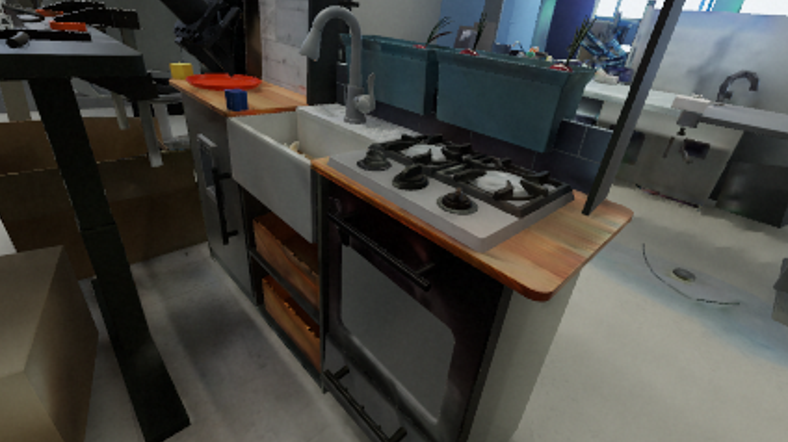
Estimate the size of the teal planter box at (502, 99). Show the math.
Actual span ≈ 23.1 cm
Edge pixels: (438, 89), (575, 112)
Span in the image = √((575 - 438)² + (112 - 89)²) = 139 px
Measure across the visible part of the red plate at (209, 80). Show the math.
Actual span ≈ 19.0 cm
Edge pixels: (188, 82), (262, 82)
Span in the image = 262 - 188 = 74 px
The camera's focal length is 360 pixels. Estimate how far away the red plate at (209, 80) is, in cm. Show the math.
Distance = focal length · actual span / span in the image = 360 · 19.0 / 74 = 92.4 cm
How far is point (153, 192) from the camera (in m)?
1.117
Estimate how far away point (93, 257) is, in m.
0.725
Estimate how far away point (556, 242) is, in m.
0.414
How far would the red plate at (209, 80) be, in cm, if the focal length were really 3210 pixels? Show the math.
Distance = focal length · actual span / span in the image = 3210 · 19.0 / 74 = 824.2 cm
